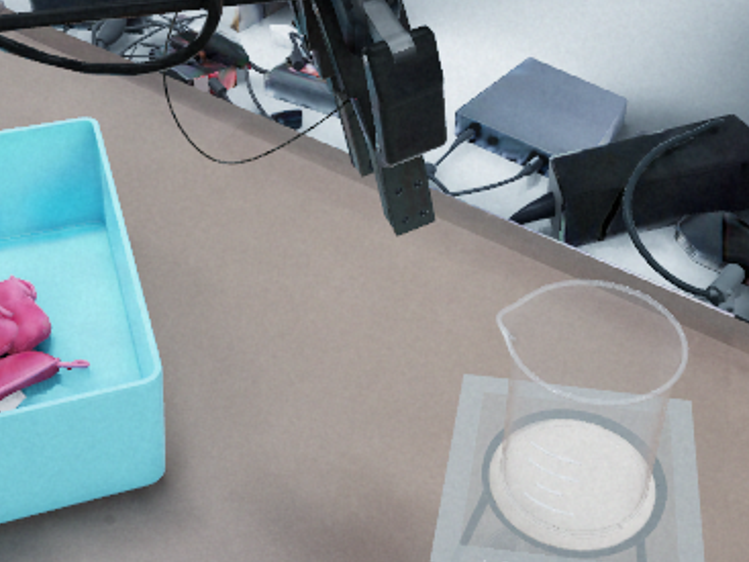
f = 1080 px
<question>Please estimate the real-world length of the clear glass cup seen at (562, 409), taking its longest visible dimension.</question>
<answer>4.8 inches.</answer>
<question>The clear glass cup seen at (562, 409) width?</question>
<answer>2.9 inches.</answer>
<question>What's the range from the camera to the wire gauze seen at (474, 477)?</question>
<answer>21.6 inches.</answer>
